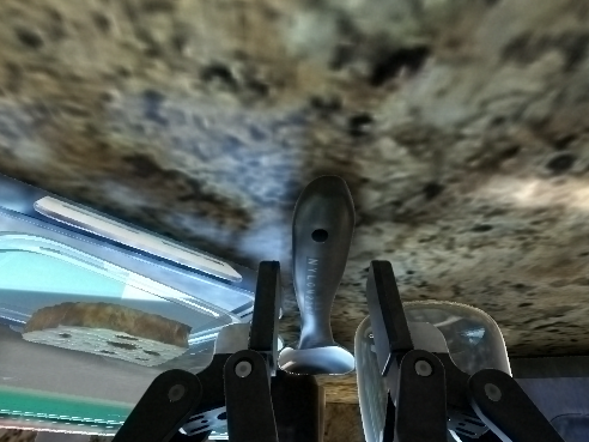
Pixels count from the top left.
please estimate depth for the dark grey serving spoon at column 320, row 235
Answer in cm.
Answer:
12.0 cm
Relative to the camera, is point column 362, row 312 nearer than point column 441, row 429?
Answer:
No
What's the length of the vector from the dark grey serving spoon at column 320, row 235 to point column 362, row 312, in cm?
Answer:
11.0 cm
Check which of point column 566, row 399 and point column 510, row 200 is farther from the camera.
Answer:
Point column 566, row 399
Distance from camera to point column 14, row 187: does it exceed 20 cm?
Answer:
No
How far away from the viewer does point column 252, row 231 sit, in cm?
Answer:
14.3 cm
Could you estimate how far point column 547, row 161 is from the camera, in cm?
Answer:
10.2 cm
